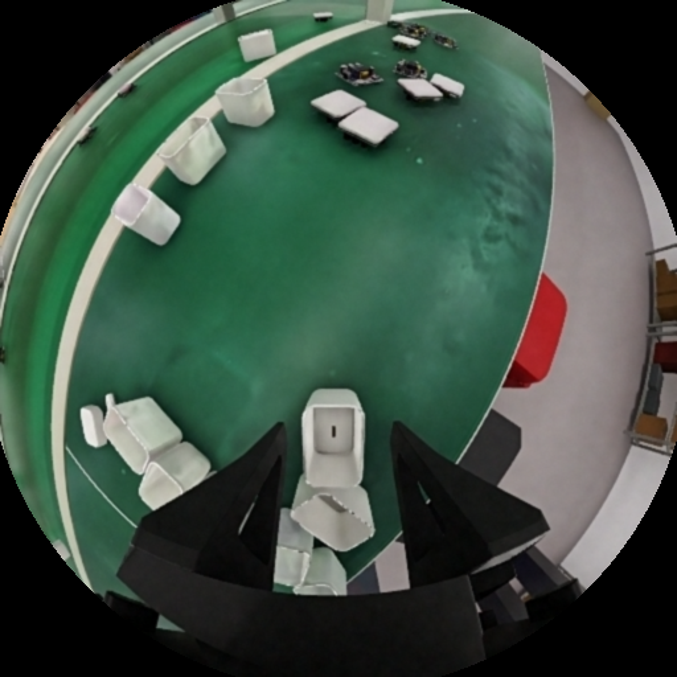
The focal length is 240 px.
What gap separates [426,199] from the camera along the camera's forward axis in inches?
6.09

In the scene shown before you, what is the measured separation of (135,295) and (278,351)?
0.137 m

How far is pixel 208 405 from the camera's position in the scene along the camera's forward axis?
0.148 meters

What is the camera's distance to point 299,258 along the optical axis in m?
0.152

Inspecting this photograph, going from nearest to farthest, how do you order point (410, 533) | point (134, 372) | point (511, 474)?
1. point (410, 533)
2. point (134, 372)
3. point (511, 474)

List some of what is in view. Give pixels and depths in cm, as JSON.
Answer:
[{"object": "white square block", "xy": [373, 122], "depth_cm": 13.6}, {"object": "white plastic charger shell", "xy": [344, 438], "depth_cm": 14.7}]

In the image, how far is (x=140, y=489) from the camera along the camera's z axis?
0.103 meters

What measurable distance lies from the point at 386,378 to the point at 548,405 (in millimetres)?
1393

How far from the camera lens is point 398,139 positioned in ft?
0.513

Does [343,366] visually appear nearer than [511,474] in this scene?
Yes

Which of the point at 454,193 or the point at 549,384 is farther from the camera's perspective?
the point at 549,384

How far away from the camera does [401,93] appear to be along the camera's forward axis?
15.9 cm

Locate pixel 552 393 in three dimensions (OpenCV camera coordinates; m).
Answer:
(1.158, 0.298, 0.938)

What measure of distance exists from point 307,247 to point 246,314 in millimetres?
59

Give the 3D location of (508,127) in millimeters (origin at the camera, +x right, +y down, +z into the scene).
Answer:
(204, -253, 161)

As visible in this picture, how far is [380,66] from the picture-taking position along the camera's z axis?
161mm

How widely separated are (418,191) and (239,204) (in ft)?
0.443

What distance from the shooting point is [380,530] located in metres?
0.147
